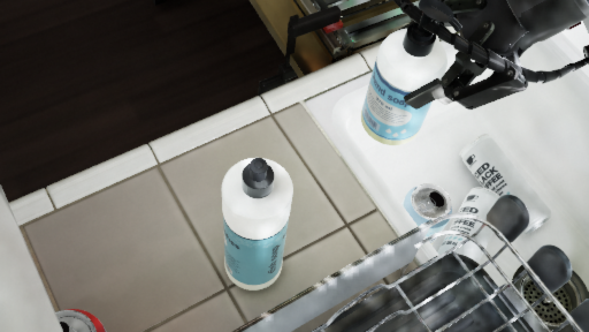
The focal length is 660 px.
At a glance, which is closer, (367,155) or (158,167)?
(158,167)

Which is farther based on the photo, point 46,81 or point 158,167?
point 46,81

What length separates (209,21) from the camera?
211.8cm

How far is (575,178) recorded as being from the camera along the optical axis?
3.205ft

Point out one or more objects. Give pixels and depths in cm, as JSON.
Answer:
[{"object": "soap bottle", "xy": [385, 88], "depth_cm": 62.1}, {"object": "dish rack", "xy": [553, 272], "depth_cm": 62.0}]

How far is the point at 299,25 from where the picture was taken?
3.523ft

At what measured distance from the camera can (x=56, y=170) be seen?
1802 millimetres

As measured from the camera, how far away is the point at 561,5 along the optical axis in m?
0.525

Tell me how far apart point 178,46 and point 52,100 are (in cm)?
41.1

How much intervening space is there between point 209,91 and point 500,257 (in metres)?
1.196

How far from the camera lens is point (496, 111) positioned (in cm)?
106.9

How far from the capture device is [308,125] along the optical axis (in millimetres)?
826

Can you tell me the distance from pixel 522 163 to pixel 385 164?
0.726 feet

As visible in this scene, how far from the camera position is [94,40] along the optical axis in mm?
2042

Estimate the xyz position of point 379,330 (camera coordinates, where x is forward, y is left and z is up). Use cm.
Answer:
(67.8, -8.7, -16.8)

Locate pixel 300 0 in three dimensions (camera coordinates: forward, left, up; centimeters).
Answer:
(115.0, -1.1, 28.7)

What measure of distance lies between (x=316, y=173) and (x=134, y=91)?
1.287 meters

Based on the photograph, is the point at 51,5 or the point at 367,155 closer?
the point at 367,155
